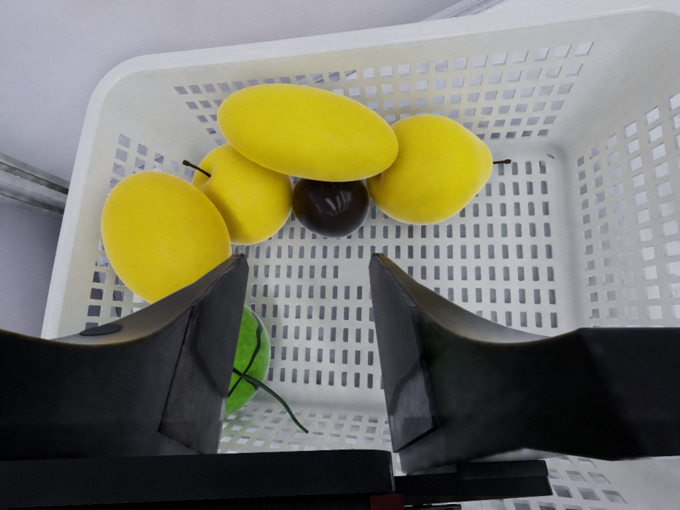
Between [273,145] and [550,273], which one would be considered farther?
[550,273]

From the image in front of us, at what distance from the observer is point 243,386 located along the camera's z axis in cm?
22.2

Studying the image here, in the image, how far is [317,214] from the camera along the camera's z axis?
0.24 meters

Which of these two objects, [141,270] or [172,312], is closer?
[172,312]

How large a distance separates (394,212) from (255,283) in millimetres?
130

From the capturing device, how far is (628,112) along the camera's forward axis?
20.4 cm

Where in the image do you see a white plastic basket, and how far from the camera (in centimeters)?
(141, 113), 24.9 centimeters

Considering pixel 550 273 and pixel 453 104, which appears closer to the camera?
pixel 453 104

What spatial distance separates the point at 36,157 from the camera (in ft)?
1.02

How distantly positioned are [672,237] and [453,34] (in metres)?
0.15

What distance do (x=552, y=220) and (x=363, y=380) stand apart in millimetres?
177

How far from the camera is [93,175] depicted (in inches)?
8.75

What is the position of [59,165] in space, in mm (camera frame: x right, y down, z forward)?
(-259, -83, 330)

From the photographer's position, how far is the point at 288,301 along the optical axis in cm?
28.1

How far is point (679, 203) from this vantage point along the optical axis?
0.17 meters

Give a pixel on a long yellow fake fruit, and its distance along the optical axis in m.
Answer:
(319,126), 0.186 m

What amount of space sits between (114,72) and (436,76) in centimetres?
20.3

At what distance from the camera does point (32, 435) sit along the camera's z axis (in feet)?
0.13

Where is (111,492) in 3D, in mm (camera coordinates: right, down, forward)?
(-17, 18, 27)
